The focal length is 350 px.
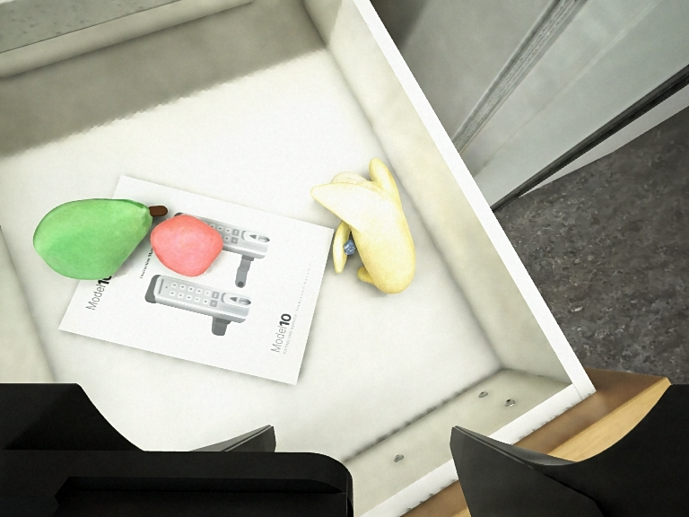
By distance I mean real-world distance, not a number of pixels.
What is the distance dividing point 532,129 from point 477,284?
0.588ft

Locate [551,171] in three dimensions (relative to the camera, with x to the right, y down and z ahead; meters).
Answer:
(0.446, -0.187, 0.761)

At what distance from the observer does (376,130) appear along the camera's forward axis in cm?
37.6

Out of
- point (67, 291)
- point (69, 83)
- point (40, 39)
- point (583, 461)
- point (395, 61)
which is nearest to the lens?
point (583, 461)

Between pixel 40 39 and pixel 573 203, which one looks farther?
pixel 573 203

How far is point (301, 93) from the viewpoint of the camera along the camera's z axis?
384 mm

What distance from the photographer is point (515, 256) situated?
0.889ft

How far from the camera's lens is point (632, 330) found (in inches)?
44.79

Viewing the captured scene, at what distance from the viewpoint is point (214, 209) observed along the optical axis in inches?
13.51

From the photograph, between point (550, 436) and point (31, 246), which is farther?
point (31, 246)

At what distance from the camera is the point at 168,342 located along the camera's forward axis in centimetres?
31.1

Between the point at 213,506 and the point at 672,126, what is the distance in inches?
73.07

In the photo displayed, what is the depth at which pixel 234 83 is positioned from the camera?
1.241 ft

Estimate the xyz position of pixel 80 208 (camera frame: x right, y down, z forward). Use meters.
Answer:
(-0.207, -0.039, 0.277)

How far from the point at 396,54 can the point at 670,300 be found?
4.575ft

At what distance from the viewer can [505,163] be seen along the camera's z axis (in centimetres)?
46.9

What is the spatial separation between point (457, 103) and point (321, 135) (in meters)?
0.174
